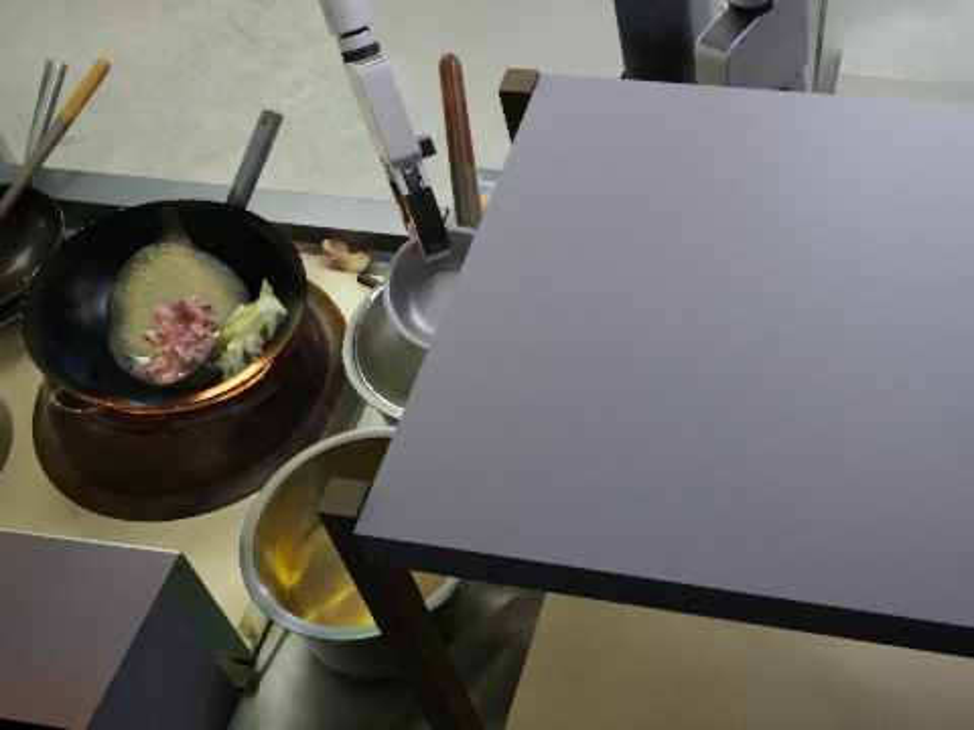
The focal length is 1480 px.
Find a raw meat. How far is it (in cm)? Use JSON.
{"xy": [201, 317], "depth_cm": 207.5}
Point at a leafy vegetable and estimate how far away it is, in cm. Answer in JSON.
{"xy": [246, 327], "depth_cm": 207.3}
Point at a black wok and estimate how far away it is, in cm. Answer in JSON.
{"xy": [98, 276], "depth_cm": 211.2}
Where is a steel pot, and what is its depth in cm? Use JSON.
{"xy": [374, 400], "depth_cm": 185.9}
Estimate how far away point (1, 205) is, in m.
2.322
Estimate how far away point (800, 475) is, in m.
1.003
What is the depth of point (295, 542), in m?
1.844
